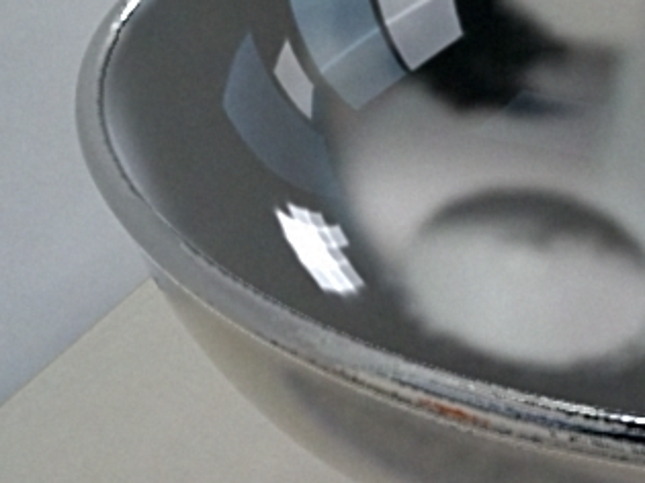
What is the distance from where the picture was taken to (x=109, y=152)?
0.057 m

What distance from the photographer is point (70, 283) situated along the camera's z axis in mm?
285

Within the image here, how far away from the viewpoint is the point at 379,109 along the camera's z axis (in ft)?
0.431

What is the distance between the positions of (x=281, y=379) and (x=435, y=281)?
67mm

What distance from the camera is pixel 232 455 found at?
229 mm

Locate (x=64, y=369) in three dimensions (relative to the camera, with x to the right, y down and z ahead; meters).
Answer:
(-0.123, 0.061, 0.281)

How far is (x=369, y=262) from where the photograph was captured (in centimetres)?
11.0

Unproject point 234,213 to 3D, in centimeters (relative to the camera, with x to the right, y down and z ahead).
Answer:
(-1.4, -0.5, 9.7)

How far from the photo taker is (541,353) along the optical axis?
9.3cm

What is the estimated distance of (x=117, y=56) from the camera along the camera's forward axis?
77 millimetres

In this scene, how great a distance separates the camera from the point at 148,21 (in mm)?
88

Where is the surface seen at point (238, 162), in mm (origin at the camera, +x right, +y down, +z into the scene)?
(-15, -15, 105)

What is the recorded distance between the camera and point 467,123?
0.438 ft
